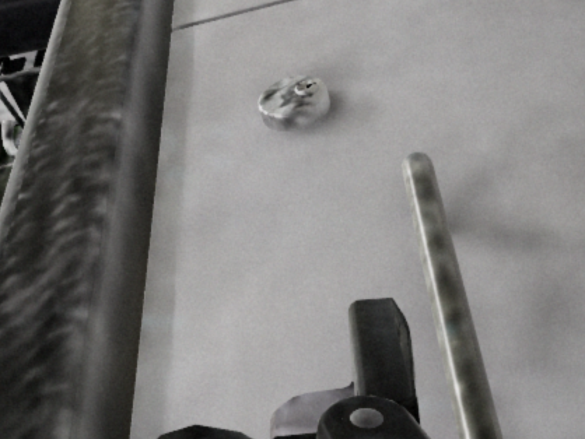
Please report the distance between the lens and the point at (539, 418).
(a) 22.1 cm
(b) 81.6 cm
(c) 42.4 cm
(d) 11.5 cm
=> a
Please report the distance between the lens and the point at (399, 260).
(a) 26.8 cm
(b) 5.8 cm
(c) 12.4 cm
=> a
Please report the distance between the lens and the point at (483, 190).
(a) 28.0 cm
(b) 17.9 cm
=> a
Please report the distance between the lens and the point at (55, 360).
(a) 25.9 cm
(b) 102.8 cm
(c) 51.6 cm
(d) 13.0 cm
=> a
